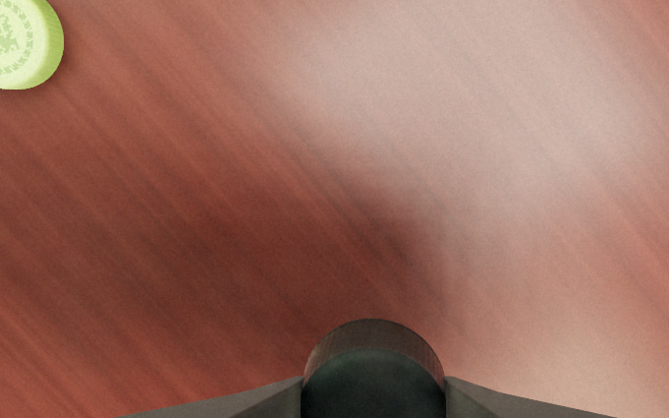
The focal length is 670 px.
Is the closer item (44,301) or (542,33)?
(542,33)

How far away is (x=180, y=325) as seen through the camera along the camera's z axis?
0.755 ft

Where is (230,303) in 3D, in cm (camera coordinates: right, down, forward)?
(-3.4, 3.1, 22.7)

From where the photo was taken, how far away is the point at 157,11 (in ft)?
0.68

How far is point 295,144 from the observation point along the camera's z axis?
214 mm

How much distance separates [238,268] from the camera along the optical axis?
0.22 metres

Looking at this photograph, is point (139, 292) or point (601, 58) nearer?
point (601, 58)

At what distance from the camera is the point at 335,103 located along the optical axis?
21.0 centimetres

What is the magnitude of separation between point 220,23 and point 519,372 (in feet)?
0.49

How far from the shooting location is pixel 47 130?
0.718ft

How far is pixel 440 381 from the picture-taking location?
13.9 cm

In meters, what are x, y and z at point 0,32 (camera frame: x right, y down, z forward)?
(-0.097, -0.052, 0.202)

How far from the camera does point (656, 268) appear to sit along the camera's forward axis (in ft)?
0.70

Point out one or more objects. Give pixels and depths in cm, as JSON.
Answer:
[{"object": "yellow green bottle cap", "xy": [27, 33], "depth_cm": 20.2}]

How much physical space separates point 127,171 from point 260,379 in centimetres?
8.2

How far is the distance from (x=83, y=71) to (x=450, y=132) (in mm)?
116

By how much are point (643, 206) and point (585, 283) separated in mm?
31
